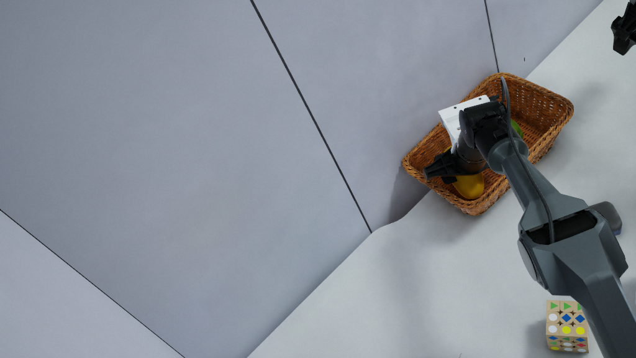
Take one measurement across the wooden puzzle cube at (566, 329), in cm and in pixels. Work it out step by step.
True size ≈ 7.7 cm
Edges: (566, 351), (568, 300)
Apparent size = √((568 - 566)² + (351 - 300)²) = 51 px
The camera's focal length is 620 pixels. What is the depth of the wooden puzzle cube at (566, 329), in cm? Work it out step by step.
Distance = focal length · true size / apparent size = 620 · 7.7 / 51 = 93.6 cm
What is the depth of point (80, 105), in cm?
71.9
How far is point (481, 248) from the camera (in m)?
1.08
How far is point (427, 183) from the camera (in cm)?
109.7
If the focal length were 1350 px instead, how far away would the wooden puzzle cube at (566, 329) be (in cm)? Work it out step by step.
Distance = focal length · true size / apparent size = 1350 · 7.7 / 51 = 203.8 cm
